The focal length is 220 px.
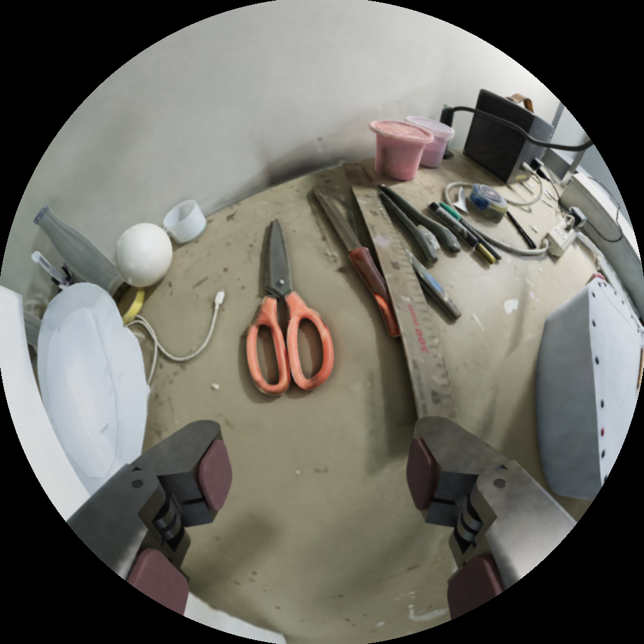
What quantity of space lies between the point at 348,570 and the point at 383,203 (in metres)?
0.503

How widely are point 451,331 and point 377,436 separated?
14.5 centimetres

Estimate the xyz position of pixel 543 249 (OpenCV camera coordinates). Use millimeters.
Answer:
(429, -141, 266)

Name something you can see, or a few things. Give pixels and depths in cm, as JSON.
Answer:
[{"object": "pale oval sheet", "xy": [132, 429], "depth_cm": 17.9}, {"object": "ruler", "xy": [422, 346], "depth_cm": 20.7}, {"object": "orange-handled scissors", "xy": [275, 266], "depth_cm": 27.1}, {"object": "pink tub", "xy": [401, 144], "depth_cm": 27.8}, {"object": "white ball", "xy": [149, 265], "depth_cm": 23.8}]

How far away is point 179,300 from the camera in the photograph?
275 millimetres

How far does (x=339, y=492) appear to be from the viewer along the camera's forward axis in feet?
0.567

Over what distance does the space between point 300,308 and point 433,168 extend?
0.449m

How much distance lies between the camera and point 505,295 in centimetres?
24.4

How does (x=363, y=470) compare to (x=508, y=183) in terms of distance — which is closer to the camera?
(x=363, y=470)

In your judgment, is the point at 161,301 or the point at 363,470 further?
the point at 161,301

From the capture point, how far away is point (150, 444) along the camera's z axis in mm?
194

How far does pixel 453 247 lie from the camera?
26.8cm

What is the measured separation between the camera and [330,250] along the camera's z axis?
0.288 m

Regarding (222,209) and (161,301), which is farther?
(222,209)

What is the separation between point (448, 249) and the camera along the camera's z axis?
28.0 centimetres

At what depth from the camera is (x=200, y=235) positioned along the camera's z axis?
1.075 ft

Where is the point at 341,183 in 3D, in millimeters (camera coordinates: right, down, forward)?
(36, -255, 357)

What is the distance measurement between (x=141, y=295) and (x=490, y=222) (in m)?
0.622
